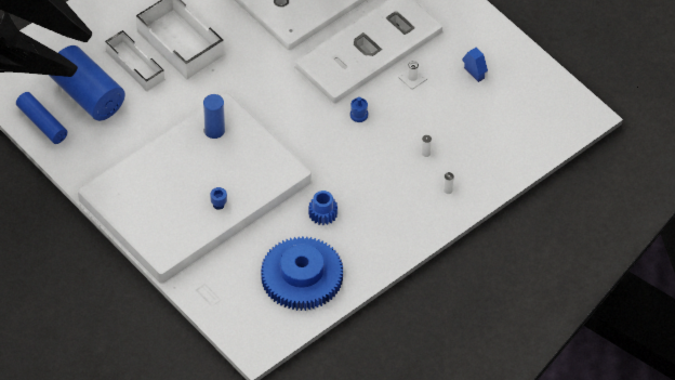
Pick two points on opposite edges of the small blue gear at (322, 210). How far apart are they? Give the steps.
Physical size ≈ 2.8 cm
Edges: (322, 190), (322, 226)
Size in the image = 226 − 190 = 36 px
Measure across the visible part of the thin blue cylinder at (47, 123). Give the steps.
Physical size ≈ 5.1 cm
Edges: (19, 95), (63, 140)
Size in the image = √((63 − 19)² + (140 − 95)²) = 63 px
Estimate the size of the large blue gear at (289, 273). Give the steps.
Physical size ≈ 6.3 cm
Edges: (260, 273), (342, 273)
Size in the image = 342 − 260 = 82 px
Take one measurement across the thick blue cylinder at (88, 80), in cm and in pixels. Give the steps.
Physical size ≈ 3.3 cm
Edges: (72, 98), (100, 68)
Size in the image = √((100 − 72)² + (98 − 68)²) = 41 px
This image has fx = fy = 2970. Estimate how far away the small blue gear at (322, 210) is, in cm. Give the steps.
Distance from the camera = focal length × physical size ÷ size in the image = 2970 × 2.8 ÷ 36 = 231.0 cm
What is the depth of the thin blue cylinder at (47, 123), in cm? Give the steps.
Distance from the camera = focal length × physical size ÷ size in the image = 2970 × 5.1 ÷ 63 = 240.4 cm
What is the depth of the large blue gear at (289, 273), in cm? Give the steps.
Distance from the camera = focal length × physical size ÷ size in the image = 2970 × 6.3 ÷ 82 = 228.2 cm
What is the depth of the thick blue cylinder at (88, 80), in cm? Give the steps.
Distance from the camera = focal length × physical size ÷ size in the image = 2970 × 3.3 ÷ 41 = 239.0 cm
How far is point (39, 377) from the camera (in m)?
2.224
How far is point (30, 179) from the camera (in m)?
2.335
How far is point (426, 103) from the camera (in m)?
2.382
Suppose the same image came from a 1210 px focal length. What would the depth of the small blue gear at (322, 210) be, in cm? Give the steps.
Distance from the camera = focal length × physical size ÷ size in the image = 1210 × 2.8 ÷ 36 = 94.1 cm
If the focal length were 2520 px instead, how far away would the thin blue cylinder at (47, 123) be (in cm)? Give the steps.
Distance from the camera = focal length × physical size ÷ size in the image = 2520 × 5.1 ÷ 63 = 204.0 cm
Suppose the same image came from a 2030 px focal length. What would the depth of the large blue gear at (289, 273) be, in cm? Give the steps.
Distance from the camera = focal length × physical size ÷ size in the image = 2030 × 6.3 ÷ 82 = 156.0 cm
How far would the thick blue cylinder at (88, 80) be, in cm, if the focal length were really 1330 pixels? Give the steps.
Distance from the camera = focal length × physical size ÷ size in the image = 1330 × 3.3 ÷ 41 = 107.0 cm
